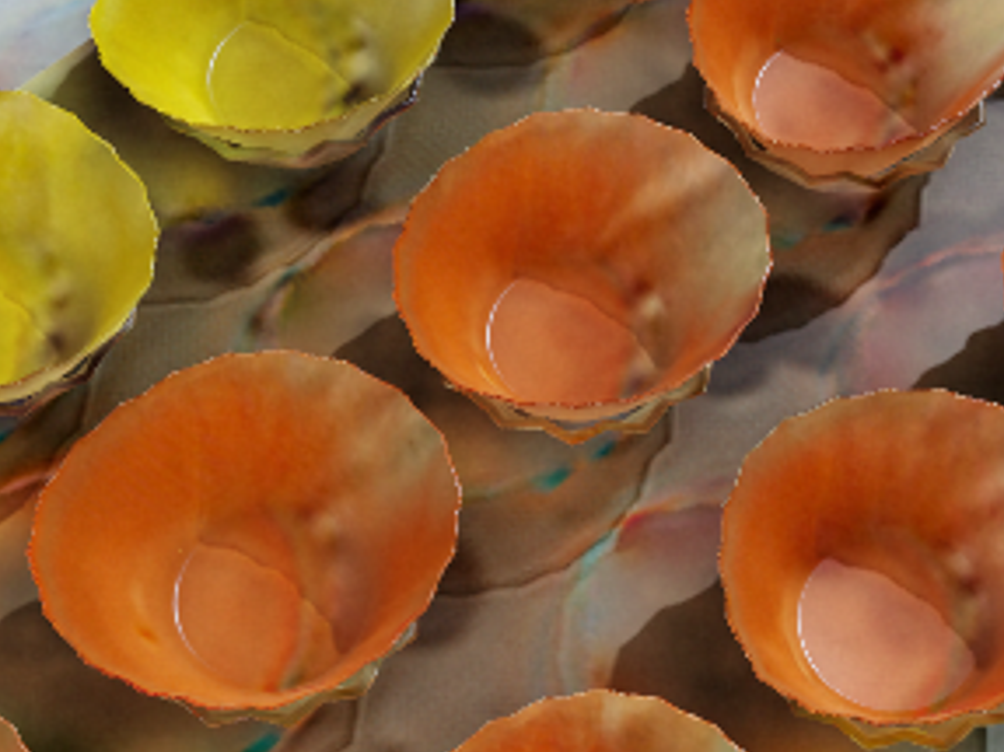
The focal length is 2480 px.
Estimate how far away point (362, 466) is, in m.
0.288
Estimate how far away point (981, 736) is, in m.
0.290
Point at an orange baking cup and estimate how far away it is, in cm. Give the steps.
Position in the image: (183, 501)
Edges: (98, 667), (405, 391)
Span in pixels = sqrt((405 - 98)**2 + (667 - 391)**2) = 413 px
Actual span ~ 4.5 cm
Depth = focal length * actual span / span in pixels = 2480 * 4.5 / 413 = 27.0 cm
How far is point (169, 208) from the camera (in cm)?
31.8
